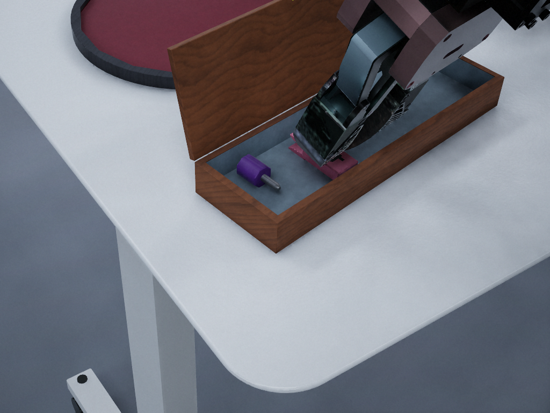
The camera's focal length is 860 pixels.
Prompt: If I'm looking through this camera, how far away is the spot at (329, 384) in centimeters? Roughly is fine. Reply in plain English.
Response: I'd estimate 141 cm.

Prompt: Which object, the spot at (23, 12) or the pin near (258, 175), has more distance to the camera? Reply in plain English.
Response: The spot at (23, 12) is the farther one.

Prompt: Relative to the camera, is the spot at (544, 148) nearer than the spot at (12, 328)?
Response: Yes

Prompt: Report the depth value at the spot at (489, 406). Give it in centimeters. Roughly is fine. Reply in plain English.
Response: The camera is 139 cm from the spot at (489, 406).

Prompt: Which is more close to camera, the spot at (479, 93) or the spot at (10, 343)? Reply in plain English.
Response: The spot at (479, 93) is closest.

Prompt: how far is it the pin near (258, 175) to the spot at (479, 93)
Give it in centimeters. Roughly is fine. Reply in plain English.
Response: It comes to 18 cm.

